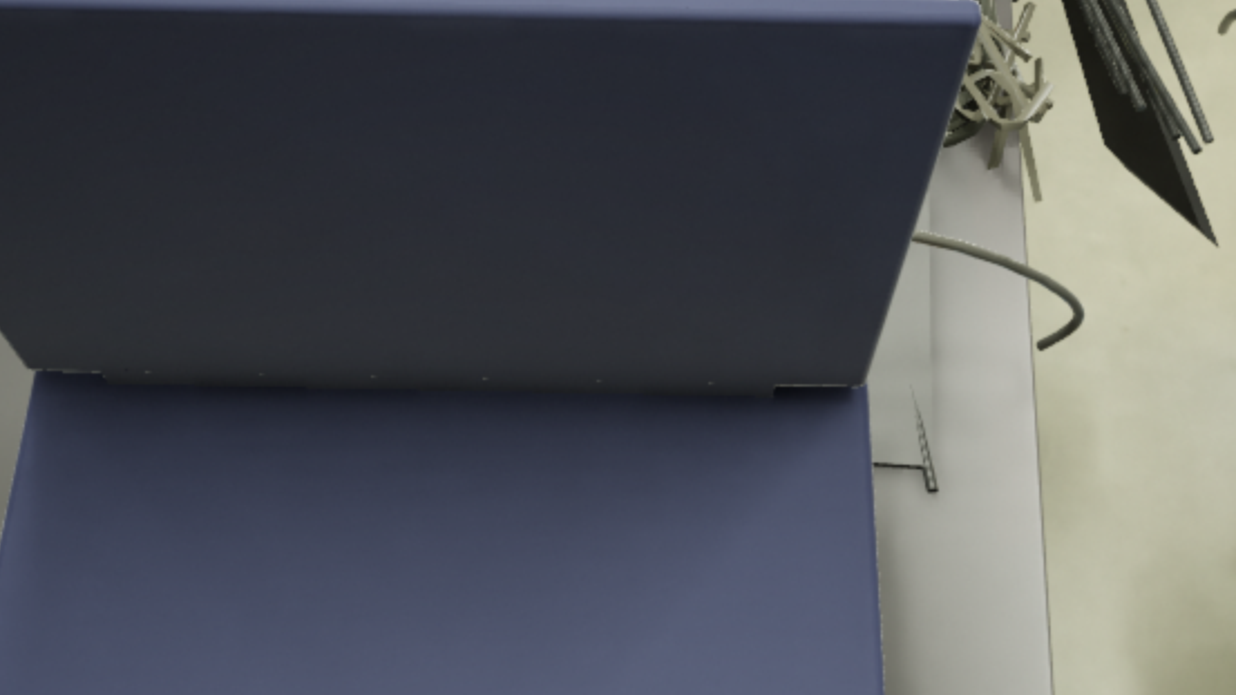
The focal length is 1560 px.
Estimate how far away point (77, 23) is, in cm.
42.2
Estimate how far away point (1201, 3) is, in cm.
203.1
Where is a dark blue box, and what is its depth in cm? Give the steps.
Pixel: (385, 307)
Edges: (13, 477), (873, 494)
Apparent size = √((873 - 13)² + (494 - 477)²) = 860 px
Physical size ≈ 33.1 cm
Depth = focal length × physical size / apparent size = 1560 × 33.1 / 860 = 60.0 cm
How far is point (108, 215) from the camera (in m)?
0.508
